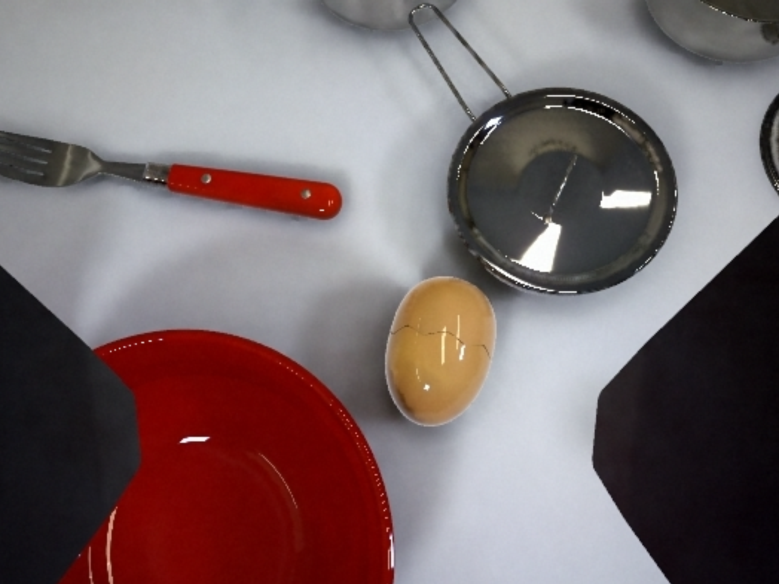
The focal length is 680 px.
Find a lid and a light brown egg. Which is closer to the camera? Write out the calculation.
Lid: pixel (583, 189), depth ≈ 29.9 cm
Light brown egg: pixel (424, 390), depth ≈ 26.7 cm
Comparison: 26.7 < 29.9
Closer to the camera: light brown egg
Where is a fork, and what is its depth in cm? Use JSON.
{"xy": [238, 187], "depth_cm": 32.8}
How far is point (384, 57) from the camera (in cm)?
35.9
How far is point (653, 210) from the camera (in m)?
0.296
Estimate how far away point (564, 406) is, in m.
0.301
